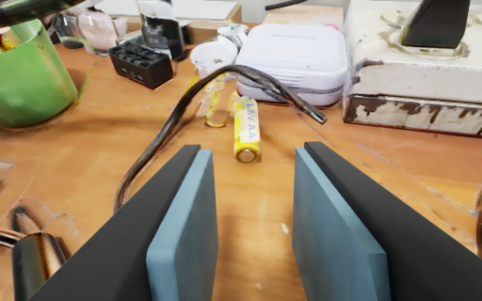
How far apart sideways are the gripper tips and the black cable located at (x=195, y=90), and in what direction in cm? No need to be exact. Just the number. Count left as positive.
3
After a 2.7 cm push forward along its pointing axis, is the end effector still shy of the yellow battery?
yes
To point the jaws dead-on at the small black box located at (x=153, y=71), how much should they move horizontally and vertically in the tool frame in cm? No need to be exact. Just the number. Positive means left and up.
(7, 3)
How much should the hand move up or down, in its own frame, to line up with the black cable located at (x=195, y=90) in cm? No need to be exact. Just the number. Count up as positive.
2
